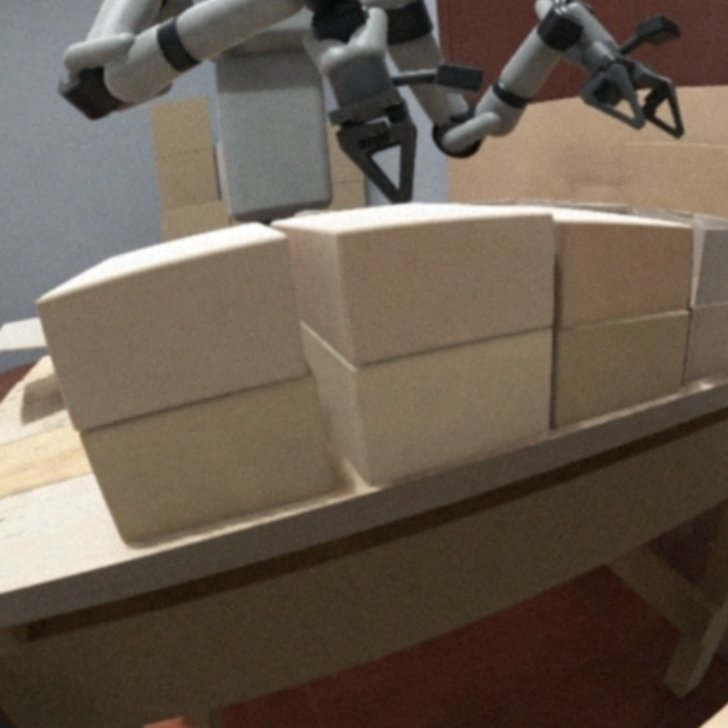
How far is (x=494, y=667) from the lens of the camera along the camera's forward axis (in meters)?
0.701

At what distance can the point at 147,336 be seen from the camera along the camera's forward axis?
0.602 feet

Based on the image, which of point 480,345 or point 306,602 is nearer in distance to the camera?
point 480,345

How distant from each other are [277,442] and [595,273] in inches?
6.71

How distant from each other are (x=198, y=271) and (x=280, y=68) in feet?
2.320

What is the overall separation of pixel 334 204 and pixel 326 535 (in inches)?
91.04

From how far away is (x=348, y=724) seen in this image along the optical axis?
2.088 ft

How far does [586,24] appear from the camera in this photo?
1.746 ft

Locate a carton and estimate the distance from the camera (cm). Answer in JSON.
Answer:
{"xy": [216, 309], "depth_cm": 18.9}

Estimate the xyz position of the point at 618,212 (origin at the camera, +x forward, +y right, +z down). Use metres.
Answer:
(0.416, 0.222, -0.143)

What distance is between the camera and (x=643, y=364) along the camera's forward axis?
264mm

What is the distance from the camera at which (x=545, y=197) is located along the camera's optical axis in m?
1.208

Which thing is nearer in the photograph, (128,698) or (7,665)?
(7,665)

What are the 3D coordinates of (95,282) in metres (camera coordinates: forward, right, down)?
(0.172, -0.098, -0.032)

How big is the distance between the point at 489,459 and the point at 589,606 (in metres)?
0.740

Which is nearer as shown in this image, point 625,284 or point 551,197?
point 625,284

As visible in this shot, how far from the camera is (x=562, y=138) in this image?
1103mm

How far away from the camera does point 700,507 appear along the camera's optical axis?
1.151 ft
